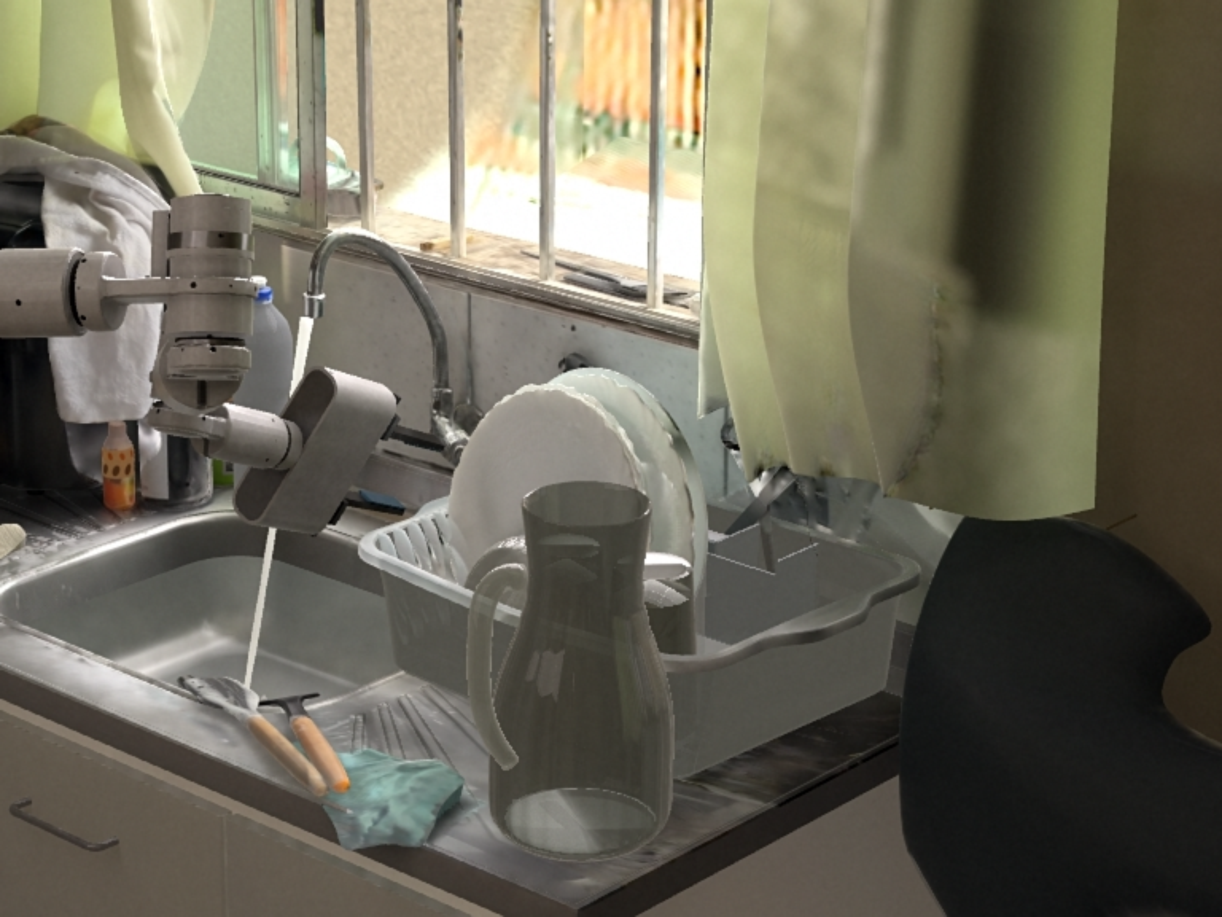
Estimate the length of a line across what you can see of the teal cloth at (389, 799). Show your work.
True size ≈ 10.9 cm
Edge pixels: (327, 799), (459, 799)
Size in pixels = 459 − 327 = 132 px
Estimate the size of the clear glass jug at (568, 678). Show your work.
True size ≈ 29.8 cm
Edge pixels: (548, 485), (587, 860)
Size in pixels = √((587 − 548)² + (860 − 485)²) = 377 px
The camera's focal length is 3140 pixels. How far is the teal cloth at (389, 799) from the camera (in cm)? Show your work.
Distance = focal length × true size ÷ size in pixels = 3140 × 10.9 ÷ 132 = 259.3 cm
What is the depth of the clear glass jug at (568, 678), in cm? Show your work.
Distance = focal length × true size ÷ size in pixels = 3140 × 29.8 ÷ 377 = 248.2 cm
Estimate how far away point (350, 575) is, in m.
3.151
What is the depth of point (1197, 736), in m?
2.548
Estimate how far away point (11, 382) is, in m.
3.198
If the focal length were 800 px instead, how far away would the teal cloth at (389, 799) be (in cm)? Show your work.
Distance = focal length × true size ÷ size in pixels = 800 × 10.9 ÷ 132 = 66.1 cm
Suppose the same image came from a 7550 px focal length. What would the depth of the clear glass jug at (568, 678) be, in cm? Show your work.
Distance = focal length × true size ÷ size in pixels = 7550 × 29.8 ÷ 377 = 596.8 cm
